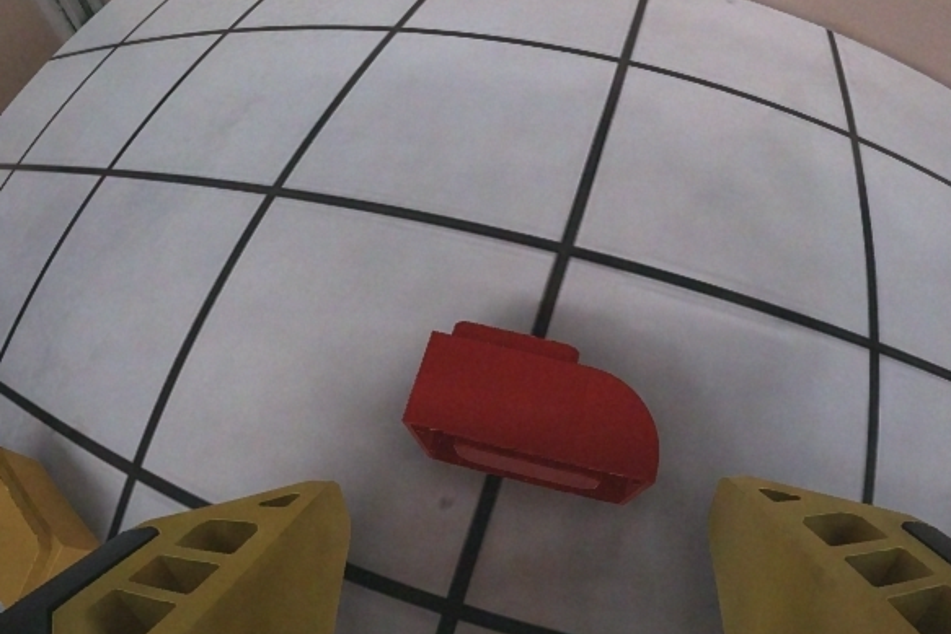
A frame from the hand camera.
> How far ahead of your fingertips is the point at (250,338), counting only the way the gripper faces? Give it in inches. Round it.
Around 2 inches
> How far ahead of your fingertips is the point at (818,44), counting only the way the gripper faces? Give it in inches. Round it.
Around 7 inches
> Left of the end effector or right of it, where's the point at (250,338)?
Left
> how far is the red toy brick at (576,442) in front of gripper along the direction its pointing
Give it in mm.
Around 5 millimeters
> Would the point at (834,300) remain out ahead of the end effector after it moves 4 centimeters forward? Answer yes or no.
Yes
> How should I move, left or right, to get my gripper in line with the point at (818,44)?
Right
